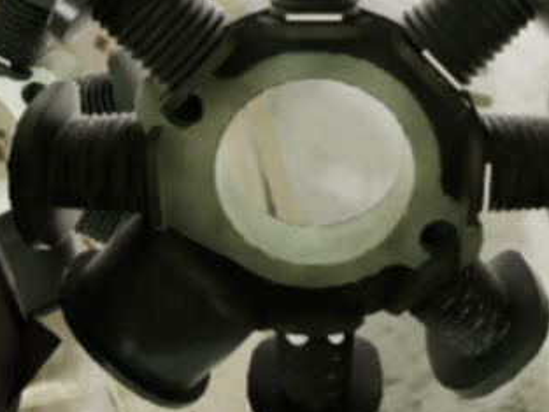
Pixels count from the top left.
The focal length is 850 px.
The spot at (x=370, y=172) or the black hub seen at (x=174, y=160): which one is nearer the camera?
the black hub seen at (x=174, y=160)
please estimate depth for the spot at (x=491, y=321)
roughly 12.9 cm
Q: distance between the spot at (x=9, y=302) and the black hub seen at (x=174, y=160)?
roughly 3.2 cm
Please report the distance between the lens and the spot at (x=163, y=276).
roughly 12.5 cm
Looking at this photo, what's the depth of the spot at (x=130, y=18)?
roughly 11.2 cm
